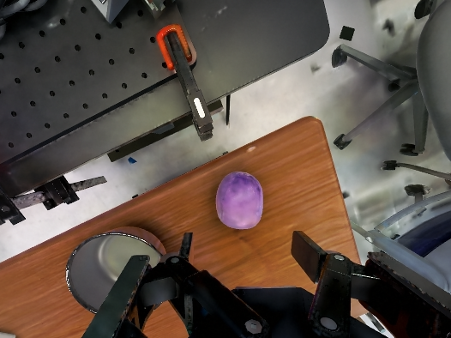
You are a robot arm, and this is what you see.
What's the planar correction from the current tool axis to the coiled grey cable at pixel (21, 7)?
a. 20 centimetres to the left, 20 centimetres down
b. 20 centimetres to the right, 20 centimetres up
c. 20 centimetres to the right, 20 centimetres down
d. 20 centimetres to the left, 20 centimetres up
d. 20 centimetres to the left, 20 centimetres up
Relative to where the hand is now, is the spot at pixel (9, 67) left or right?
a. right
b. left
b. left
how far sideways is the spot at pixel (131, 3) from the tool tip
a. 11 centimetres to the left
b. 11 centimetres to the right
a. 11 centimetres to the left
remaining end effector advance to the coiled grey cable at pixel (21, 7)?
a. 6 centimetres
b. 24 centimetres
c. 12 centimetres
a. 6 centimetres
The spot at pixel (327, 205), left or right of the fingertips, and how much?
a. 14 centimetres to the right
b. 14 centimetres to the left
a. 14 centimetres to the right
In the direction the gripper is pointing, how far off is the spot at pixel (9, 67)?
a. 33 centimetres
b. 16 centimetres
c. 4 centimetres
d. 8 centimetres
d. 8 centimetres
